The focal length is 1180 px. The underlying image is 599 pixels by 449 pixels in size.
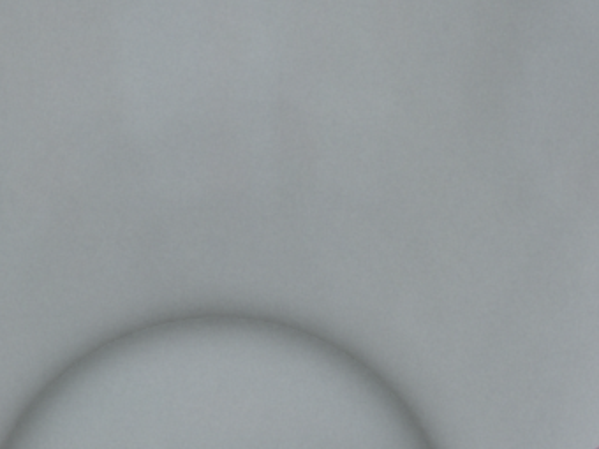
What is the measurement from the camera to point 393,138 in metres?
0.14

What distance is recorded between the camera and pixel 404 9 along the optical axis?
0.402 feet

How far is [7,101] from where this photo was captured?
0.13 meters

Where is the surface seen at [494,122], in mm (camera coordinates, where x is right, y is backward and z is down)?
(20, -124, -11)

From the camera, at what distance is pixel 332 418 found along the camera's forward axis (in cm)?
16.7

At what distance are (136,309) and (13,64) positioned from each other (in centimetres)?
5.3

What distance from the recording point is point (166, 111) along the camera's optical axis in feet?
0.46

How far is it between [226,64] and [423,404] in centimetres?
5.7

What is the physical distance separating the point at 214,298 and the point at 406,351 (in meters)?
0.03

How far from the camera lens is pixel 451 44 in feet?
0.40

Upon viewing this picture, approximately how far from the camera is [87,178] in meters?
0.14

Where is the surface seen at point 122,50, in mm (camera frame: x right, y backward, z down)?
(-20, -132, -20)

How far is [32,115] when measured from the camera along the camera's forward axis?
133mm

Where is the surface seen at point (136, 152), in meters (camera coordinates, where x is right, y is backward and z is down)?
(-0.020, -0.146, -0.009)

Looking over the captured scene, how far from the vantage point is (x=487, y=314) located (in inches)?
5.51

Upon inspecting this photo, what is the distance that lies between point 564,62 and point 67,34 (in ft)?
0.17
